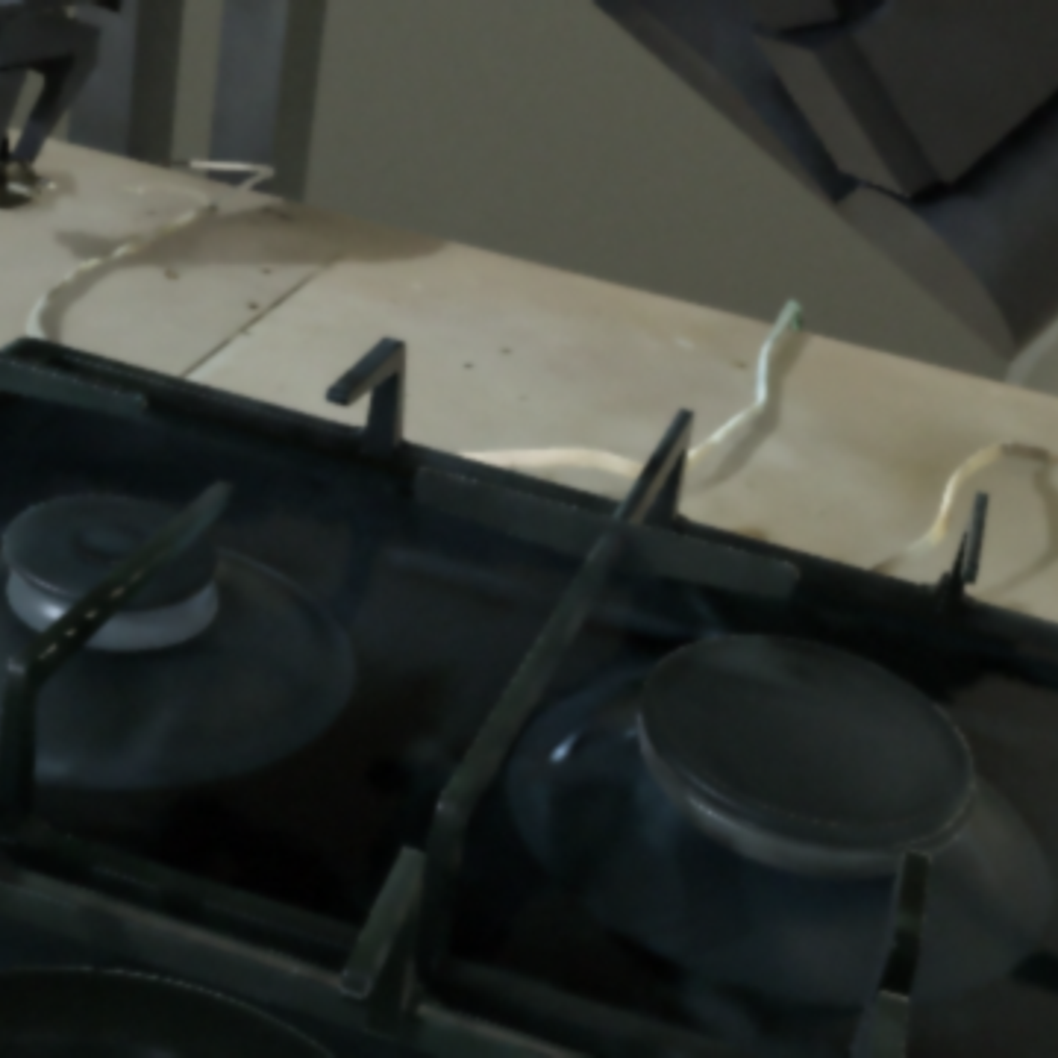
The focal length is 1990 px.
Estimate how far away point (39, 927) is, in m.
0.454
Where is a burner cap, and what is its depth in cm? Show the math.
Position in the image: (789, 747)
Endpoints: (644, 687), (969, 796)
Apparent size = √((969 − 644)² + (796 − 687)²) = 343 px
Actual size ≈ 9.1 cm
Distance = focal length × actual size ÷ apparent size = 1990 × 9.1 ÷ 343 = 52.8 cm
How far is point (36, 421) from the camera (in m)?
0.695
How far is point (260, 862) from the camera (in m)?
0.496
